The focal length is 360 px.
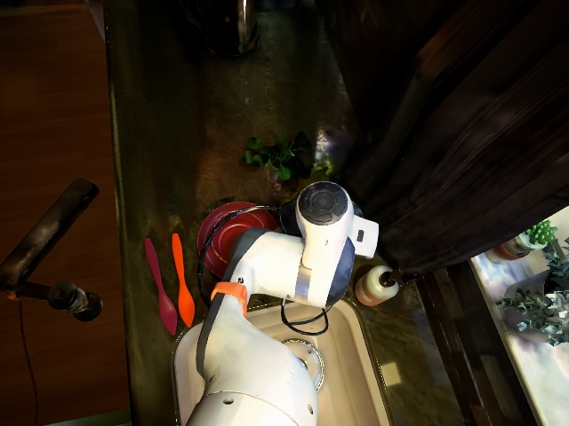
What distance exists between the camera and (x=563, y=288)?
0.47 m

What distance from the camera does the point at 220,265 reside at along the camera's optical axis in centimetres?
81.0

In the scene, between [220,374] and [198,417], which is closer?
[198,417]

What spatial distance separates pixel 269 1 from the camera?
1.07 metres

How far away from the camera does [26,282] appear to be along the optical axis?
1.865ft

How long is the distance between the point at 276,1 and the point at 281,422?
112.7 centimetres

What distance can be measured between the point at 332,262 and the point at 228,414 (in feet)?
0.85

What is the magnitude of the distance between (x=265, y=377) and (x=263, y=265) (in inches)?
8.32

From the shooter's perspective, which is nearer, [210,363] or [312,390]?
[312,390]

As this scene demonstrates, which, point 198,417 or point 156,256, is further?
point 156,256

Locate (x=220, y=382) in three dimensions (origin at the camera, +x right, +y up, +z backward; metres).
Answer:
(-0.056, -0.148, -0.316)

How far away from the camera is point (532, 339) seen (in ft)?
1.70

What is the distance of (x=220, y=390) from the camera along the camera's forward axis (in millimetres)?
305

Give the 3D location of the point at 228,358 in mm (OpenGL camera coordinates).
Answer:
(-53, -137, -339)

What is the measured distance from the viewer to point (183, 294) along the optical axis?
2.530 feet

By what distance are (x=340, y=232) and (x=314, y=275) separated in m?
0.07

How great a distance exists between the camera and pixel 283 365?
1.079ft
